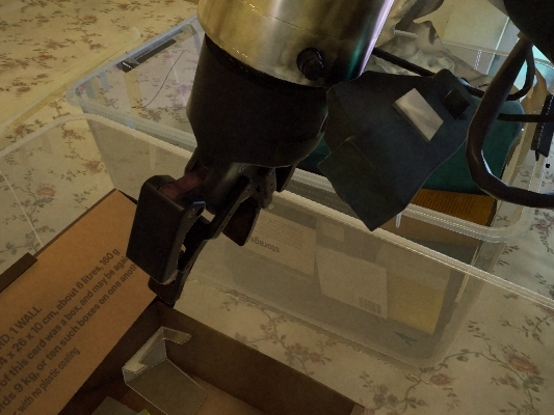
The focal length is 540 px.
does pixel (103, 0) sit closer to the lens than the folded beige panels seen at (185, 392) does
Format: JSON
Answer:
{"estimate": false}
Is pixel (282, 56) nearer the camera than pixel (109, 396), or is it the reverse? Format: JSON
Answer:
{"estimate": "pixel (282, 56)"}
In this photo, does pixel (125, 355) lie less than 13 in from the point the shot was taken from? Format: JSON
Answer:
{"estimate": false}
